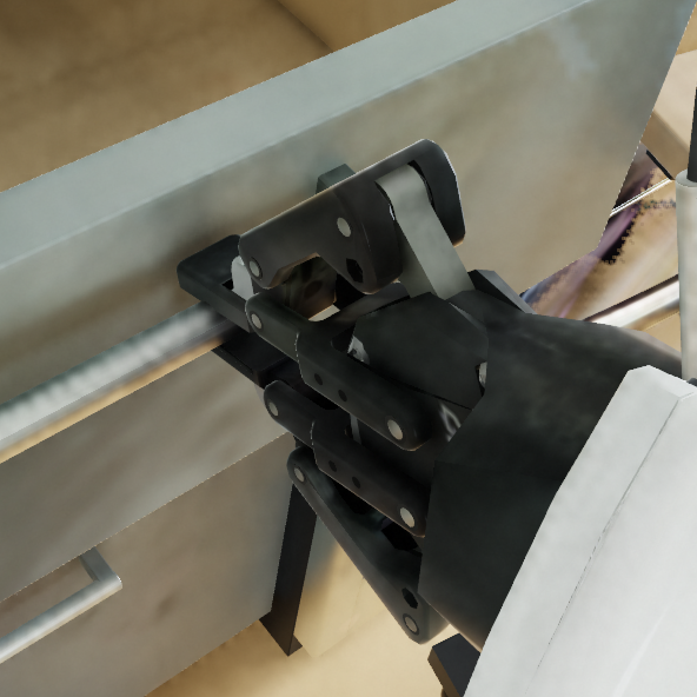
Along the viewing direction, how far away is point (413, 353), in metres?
0.267
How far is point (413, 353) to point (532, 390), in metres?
0.035
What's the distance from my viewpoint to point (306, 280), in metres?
0.307
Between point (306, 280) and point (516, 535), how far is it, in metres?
0.099
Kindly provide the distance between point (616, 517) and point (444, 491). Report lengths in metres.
0.086
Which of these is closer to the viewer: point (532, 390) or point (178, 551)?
point (532, 390)
